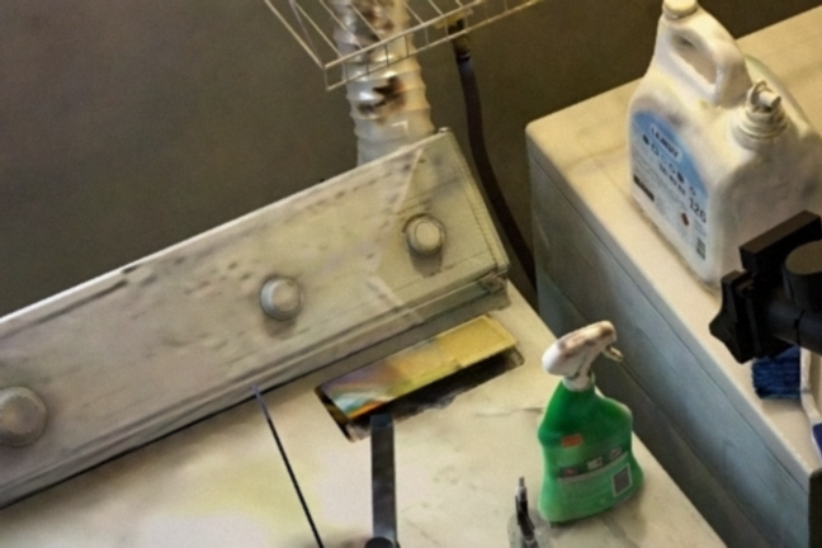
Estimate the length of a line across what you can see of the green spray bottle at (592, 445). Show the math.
Real size ≈ 10.2 cm
Edge pixels: (542, 455), (631, 438)
Size in the image = √((631 − 542)² + (455 − 438)²) = 91 px
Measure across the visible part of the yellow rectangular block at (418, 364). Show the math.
Real size ≈ 21.9 cm
Edge pixels: (333, 403), (504, 327)
Size in the image = √((504 − 333)² + (403 − 327)²) = 187 px
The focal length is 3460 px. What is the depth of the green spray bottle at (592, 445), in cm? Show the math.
Distance = focal length × real size / size in the image = 3460 × 10.2 / 91 = 387.8 cm
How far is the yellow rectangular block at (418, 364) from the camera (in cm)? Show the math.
Distance = focal length × real size / size in the image = 3460 × 21.9 / 187 = 405.2 cm
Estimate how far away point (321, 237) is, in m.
3.93
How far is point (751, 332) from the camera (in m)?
3.56
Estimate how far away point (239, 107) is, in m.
4.22
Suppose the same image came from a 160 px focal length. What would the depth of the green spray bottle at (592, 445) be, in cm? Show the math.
Distance = focal length × real size / size in the image = 160 × 10.2 / 91 = 17.9 cm
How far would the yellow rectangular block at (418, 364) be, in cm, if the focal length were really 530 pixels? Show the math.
Distance = focal length × real size / size in the image = 530 × 21.9 / 187 = 62.1 cm
